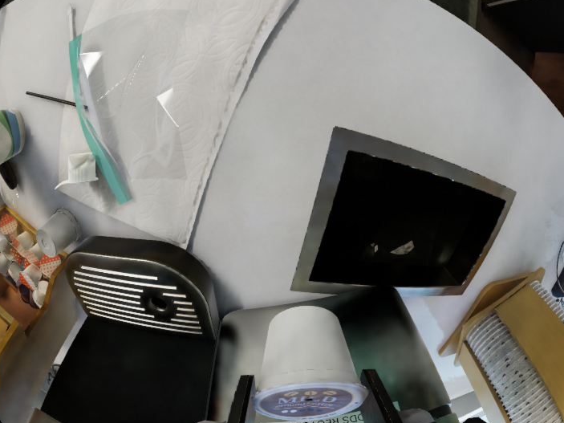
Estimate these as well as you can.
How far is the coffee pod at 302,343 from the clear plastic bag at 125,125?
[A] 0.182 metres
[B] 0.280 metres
[A] 0.182 metres
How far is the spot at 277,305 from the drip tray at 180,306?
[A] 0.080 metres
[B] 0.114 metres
[B] 0.114 metres
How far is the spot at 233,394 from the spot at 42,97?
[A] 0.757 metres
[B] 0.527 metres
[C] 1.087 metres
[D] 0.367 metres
[D] 0.367 metres
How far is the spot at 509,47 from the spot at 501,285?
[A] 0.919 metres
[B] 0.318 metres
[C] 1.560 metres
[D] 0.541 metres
[C] 1.560 metres
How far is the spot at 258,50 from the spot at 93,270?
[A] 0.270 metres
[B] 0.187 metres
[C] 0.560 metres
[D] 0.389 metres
[A] 0.270 metres
